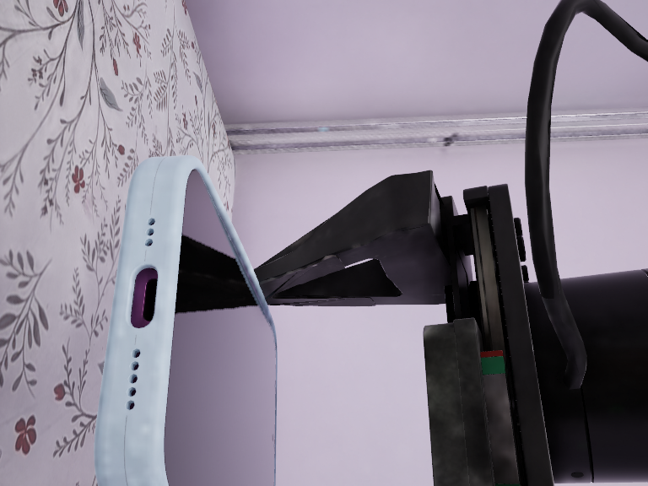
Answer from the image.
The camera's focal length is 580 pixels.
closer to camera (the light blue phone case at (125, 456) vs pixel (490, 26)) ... The light blue phone case at (125, 456).
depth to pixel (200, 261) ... 13.1 cm.
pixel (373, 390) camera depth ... 61.3 cm.
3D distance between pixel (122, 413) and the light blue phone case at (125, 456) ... 0.7 cm.
